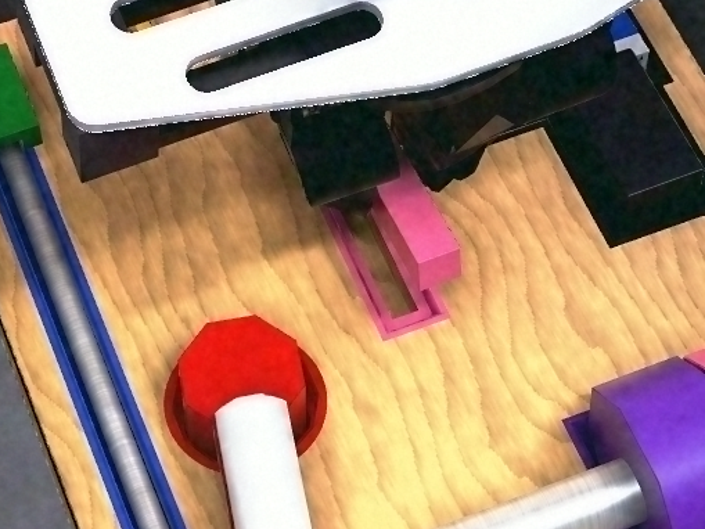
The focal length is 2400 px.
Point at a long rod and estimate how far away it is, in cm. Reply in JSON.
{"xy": [36, 219], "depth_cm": 55.7}
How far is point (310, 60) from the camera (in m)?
0.41
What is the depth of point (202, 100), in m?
0.41
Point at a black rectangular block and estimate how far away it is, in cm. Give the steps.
Pixel: (635, 133)
Opposite edges: (588, 166), (672, 115)
Apparent size = sqrt((672 - 588)^2 + (166 - 115)^2) = 98 px
True size: about 2.2 cm
Depth = focal length * true size / apparent size = 2400 * 2.2 / 98 = 53.9 cm
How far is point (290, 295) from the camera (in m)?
0.54
